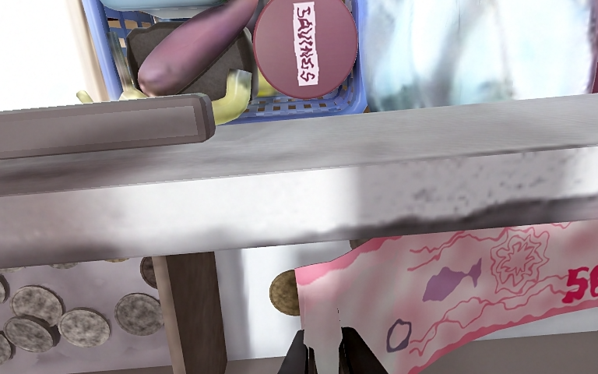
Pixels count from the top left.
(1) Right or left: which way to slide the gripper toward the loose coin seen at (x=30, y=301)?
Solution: That's left.
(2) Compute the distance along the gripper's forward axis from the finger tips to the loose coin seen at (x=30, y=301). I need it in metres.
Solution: 0.060 m or so.
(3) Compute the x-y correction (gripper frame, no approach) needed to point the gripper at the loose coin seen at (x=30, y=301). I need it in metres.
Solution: You'd move 0.130 m to the left and 0.030 m down.
